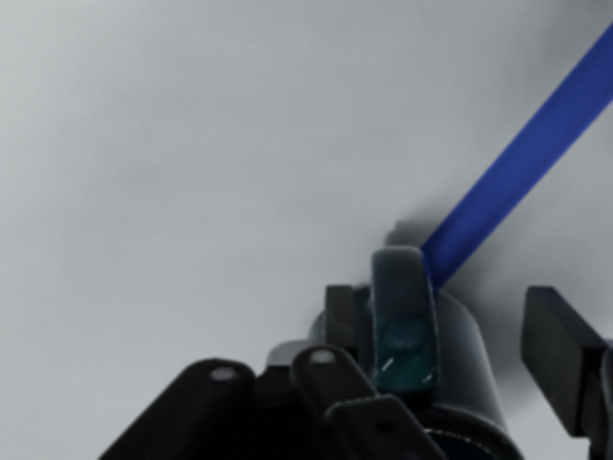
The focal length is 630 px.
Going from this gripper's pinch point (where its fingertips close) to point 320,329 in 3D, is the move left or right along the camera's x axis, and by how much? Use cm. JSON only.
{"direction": "left", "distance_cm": 2.8}

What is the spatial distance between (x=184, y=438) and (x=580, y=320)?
93 millimetres

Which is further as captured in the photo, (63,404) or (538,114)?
(63,404)

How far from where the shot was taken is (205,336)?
13.49 inches

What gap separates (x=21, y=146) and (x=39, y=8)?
6.3 centimetres

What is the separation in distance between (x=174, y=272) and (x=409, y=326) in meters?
0.133

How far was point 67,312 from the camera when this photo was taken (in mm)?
337

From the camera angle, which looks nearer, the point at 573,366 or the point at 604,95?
the point at 573,366

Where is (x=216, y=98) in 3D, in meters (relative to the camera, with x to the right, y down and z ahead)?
(-0.038, -0.056, 0.267)

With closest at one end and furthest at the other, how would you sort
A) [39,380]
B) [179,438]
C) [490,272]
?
[179,438] < [490,272] < [39,380]

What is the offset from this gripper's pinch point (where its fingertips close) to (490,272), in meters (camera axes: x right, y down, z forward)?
(0.058, -0.002, 0.142)

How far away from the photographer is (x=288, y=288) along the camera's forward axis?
322 millimetres

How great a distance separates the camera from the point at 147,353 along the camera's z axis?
0.352 metres

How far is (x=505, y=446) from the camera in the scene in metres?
0.244

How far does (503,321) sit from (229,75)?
0.620 feet

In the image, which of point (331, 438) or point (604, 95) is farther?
point (604, 95)

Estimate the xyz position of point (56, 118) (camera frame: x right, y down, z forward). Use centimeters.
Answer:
(-10.7, -4.8, 27.7)

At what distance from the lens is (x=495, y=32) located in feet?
0.806

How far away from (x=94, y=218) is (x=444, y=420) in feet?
0.605

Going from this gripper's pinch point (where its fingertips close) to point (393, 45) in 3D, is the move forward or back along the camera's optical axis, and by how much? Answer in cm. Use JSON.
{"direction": "forward", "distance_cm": 8.3}

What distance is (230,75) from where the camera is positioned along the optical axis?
26.2 cm

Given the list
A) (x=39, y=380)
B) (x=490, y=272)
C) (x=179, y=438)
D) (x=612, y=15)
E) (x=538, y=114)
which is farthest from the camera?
(x=39, y=380)

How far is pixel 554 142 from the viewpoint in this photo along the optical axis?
27.0 centimetres

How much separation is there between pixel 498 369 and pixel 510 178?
0.403 ft

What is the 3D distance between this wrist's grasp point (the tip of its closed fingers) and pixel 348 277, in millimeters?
149

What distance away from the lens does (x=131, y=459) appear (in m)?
0.092

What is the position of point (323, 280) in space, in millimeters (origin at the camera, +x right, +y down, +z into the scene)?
(9, 26, 318)
